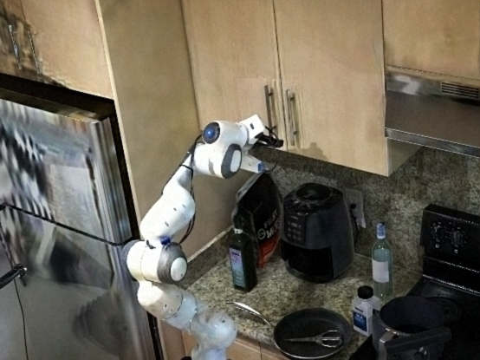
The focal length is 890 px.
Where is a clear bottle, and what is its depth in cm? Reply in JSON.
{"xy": [385, 278], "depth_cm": 327.2}
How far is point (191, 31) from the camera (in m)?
3.192
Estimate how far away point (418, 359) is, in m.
2.272
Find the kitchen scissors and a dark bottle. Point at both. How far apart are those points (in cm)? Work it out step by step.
Kitchen scissors: pixel (323, 338), depth ~ 312.3 cm
Dark bottle: pixel (241, 258), depth ~ 335.6 cm
Offset in the image plane ~ 39.0 cm
Depth offset = 335.6 - 312.3 = 23.3 cm
Straight-line distance = sqrt(offset in the image plane**2 + depth offset**2) = sqrt(39.0**2 + 23.3**2) = 45.4 cm
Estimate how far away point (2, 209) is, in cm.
354.7
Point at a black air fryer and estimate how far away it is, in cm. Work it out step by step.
Location: (310, 237)
Edge pixels: (310, 182), (320, 283)
Apparent size = sqrt((320 - 310)**2 + (283 - 182)**2) = 101 px
Real size ~ 38.9 cm
Depth = focal length * real size / apparent size = 890 * 38.9 / 101 = 342.8 cm
